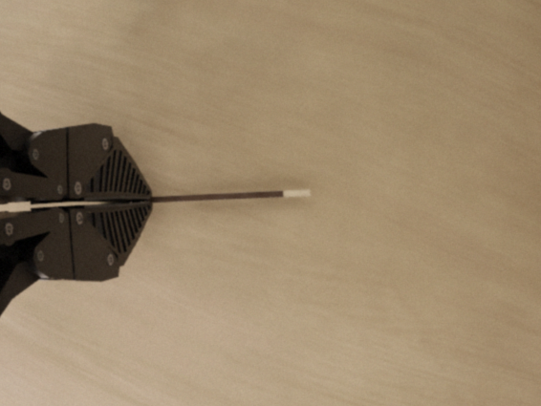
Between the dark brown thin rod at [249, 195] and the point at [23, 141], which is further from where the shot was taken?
the dark brown thin rod at [249, 195]
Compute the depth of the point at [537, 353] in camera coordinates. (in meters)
It's 0.205 m away.
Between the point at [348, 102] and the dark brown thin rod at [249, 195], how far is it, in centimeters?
That's roughly 7.2 cm.
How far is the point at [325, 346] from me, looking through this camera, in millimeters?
222 mm, roughly.
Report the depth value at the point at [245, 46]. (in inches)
Roughly 9.0 in from the viewpoint.
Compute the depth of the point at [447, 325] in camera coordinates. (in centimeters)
It's 21.3 cm away.
